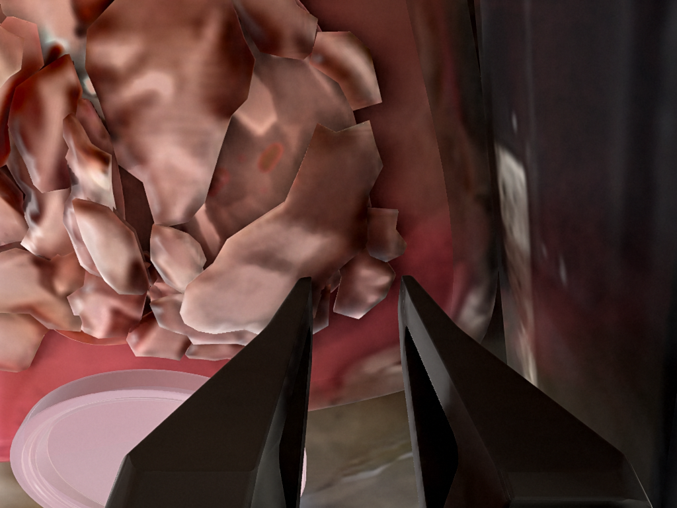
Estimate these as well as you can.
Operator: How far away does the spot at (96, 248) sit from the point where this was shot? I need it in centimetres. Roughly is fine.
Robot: Its depth is about 12 centimetres.
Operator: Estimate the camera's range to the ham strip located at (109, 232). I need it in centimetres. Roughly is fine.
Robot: Estimated at 12 centimetres.
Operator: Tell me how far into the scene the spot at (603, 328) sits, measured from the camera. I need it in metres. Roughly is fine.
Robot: Roughly 0.08 metres.
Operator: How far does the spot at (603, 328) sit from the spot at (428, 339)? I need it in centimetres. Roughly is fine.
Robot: About 3 centimetres, straight-line.
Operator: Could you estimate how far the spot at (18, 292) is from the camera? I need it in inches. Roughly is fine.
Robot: Depth: 6 inches.
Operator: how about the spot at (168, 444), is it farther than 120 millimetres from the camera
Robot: No.
